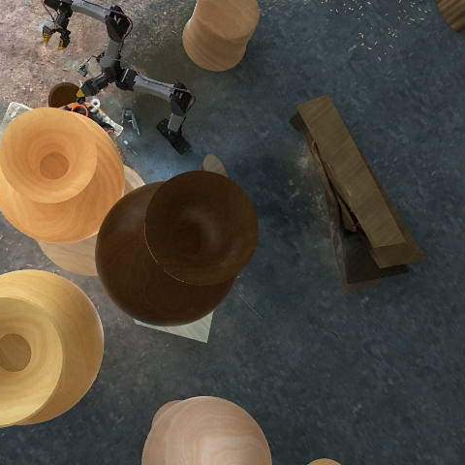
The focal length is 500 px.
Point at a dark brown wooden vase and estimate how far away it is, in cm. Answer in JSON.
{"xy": [204, 225], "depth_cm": 144.0}
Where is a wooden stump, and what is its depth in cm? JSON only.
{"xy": [224, 45], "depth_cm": 242.4}
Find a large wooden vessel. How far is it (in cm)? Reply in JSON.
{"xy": [74, 182], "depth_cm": 142.1}
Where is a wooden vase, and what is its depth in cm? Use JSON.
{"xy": [0, 341], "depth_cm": 139.2}
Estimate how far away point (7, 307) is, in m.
1.17
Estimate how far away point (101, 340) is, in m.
1.66
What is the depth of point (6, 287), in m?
1.56
